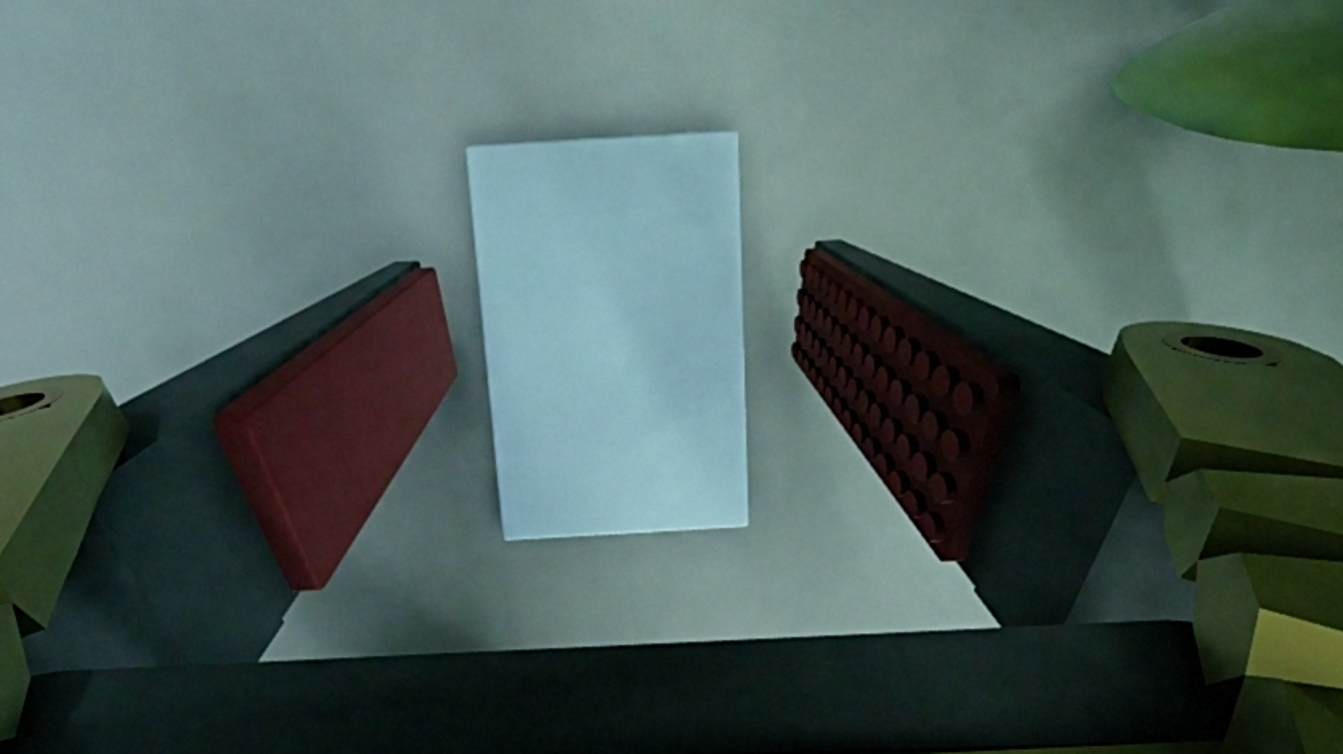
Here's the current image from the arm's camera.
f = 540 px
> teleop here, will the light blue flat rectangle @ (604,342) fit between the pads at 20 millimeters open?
nope
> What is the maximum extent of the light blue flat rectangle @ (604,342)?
84 millimeters
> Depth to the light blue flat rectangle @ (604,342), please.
116 millimeters
